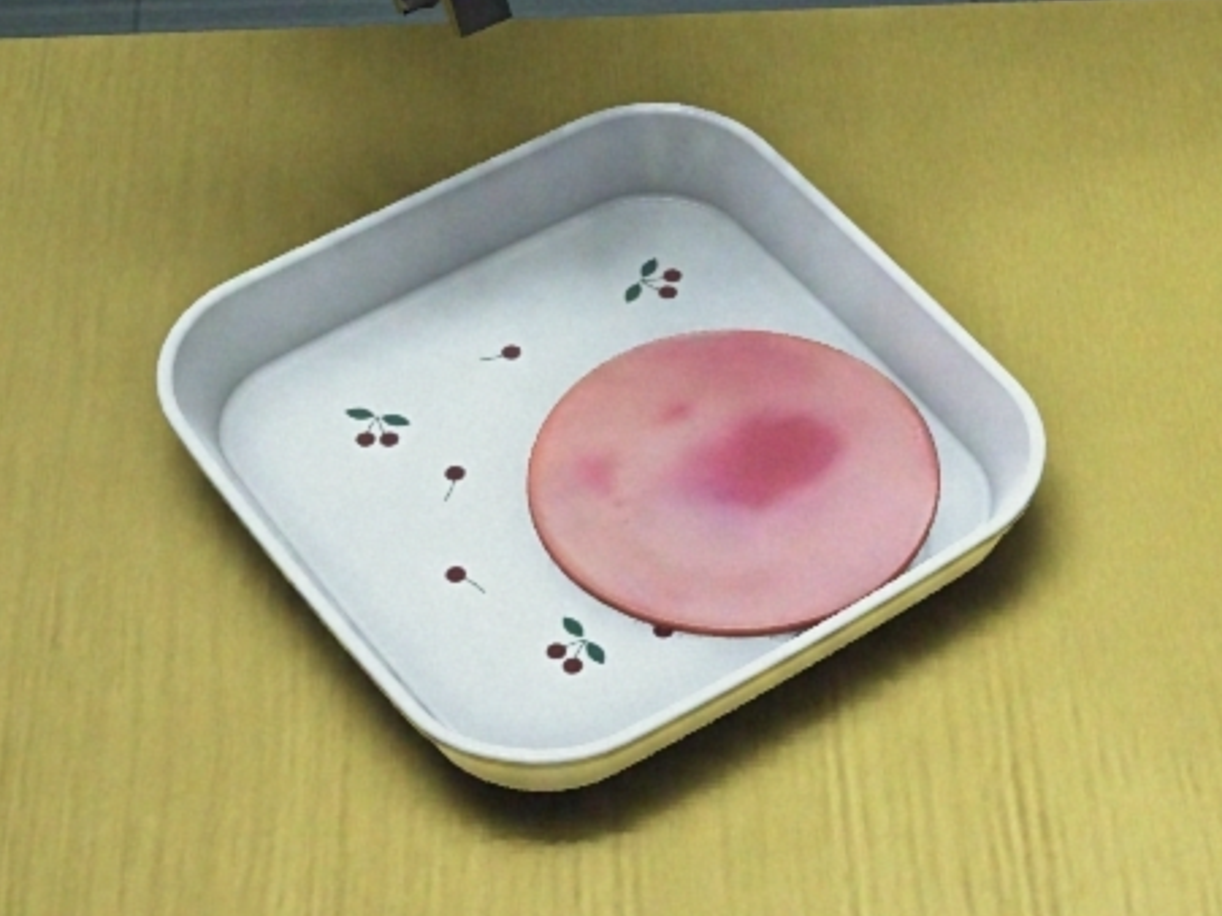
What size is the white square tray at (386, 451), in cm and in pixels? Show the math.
Actual size ~ 14.6 cm
Edge pixels: (300, 597), (891, 260)
Size in the image = sqrt((891 - 300)**2 + (597 - 260)**2) = 680 px
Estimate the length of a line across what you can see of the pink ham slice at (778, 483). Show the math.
Actual size ~ 8.5 cm
Edge pixels: (526, 483), (939, 483)
Size in the image = 939 - 526 = 413 px
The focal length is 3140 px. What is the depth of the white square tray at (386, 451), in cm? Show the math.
Distance from the camera = focal length * actual size / size in the image = 3140 * 14.6 / 680 = 67.4 cm
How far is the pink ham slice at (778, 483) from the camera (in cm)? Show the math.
Distance from the camera = focal length * actual size / size in the image = 3140 * 8.5 / 413 = 64.6 cm
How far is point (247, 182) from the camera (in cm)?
70.5
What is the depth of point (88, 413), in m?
0.657
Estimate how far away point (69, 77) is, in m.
0.725
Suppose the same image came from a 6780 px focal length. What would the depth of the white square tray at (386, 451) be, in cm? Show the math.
Distance from the camera = focal length * actual size / size in the image = 6780 * 14.6 / 680 = 145.6 cm
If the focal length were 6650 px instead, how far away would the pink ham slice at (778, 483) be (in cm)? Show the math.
Distance from the camera = focal length * actual size / size in the image = 6650 * 8.5 / 413 = 136.9 cm
